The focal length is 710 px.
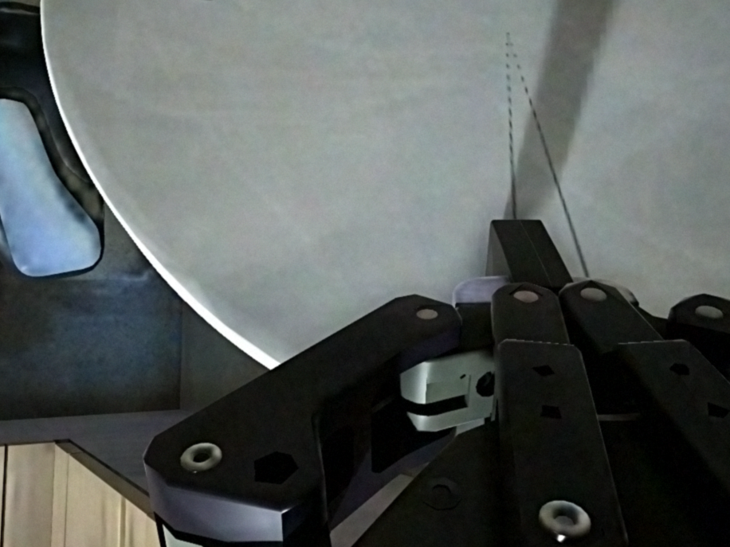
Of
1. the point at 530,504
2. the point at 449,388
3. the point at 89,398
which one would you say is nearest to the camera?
the point at 530,504

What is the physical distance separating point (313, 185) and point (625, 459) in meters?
0.111

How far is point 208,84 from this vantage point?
0.187m

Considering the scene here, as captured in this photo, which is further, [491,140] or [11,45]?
[11,45]

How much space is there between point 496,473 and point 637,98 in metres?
0.163

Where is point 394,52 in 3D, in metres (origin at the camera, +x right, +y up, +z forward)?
(0.009, 0.064, 0.205)

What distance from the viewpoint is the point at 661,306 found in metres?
0.184

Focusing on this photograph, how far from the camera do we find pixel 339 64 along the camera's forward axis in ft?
0.653

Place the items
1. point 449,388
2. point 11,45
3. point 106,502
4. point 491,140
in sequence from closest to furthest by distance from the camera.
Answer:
point 449,388 → point 491,140 → point 106,502 → point 11,45

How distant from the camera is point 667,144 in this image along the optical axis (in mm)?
208

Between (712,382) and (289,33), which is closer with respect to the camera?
(712,382)

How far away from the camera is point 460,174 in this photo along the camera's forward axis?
0.191 meters

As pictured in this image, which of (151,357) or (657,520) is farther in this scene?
(151,357)

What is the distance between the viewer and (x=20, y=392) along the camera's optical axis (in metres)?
1.187

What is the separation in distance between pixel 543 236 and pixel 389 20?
0.091m

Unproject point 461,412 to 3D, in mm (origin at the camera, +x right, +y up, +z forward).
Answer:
(17, -25, 126)

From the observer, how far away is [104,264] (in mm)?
1272

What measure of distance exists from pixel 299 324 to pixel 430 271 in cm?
3.6

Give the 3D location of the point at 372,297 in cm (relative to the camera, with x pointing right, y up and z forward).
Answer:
(0.2, -0.6, 17.1)

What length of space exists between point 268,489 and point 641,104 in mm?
179

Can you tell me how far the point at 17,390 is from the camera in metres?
1.185

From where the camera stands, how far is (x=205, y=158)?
178mm

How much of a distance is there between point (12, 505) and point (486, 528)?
99.6 cm
